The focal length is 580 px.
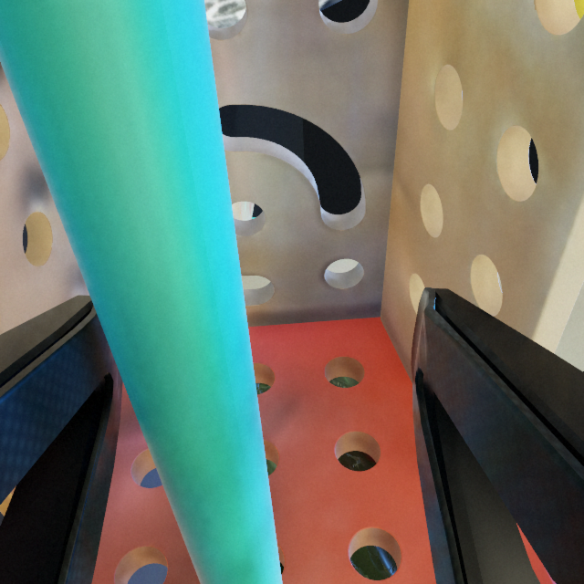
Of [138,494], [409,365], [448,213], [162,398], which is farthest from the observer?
[409,365]

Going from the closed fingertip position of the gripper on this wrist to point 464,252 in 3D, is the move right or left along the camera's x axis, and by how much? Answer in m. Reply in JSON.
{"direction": "right", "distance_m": 0.049}

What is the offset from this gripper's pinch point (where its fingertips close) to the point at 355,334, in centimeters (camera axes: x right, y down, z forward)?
(2.9, 1.0, 15.2)

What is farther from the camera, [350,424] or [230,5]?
[230,5]

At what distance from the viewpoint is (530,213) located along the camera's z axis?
12.0 cm

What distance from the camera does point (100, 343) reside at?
72 millimetres

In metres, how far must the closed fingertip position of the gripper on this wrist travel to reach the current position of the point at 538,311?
0.069

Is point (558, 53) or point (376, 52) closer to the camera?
point (558, 53)

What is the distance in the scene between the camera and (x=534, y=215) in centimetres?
11.9

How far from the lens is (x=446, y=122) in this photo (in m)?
0.153

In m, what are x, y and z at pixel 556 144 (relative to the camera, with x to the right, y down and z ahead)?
(0.049, -0.028, 0.108)

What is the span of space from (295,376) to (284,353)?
1.3cm

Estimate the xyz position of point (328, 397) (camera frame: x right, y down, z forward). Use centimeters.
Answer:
(1.3, 3.9, 21.4)

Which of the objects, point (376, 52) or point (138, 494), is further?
point (138, 494)

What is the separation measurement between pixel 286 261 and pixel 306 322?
0.035 m

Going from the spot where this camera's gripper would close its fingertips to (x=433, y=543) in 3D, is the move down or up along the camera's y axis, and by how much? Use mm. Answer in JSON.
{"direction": "down", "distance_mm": 25}

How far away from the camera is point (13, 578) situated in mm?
65

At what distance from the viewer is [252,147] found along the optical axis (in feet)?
0.622

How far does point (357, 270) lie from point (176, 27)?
0.652ft

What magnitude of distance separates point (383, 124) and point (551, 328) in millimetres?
88

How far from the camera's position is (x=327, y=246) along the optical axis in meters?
0.216

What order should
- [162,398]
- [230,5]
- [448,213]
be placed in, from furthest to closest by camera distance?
[230,5] → [448,213] → [162,398]

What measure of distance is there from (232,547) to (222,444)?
1.06 inches

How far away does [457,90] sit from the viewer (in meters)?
0.155

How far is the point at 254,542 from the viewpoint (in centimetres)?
8.9

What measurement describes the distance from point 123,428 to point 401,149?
0.137 m

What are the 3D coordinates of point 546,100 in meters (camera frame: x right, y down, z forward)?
(0.048, -0.036, 0.108)
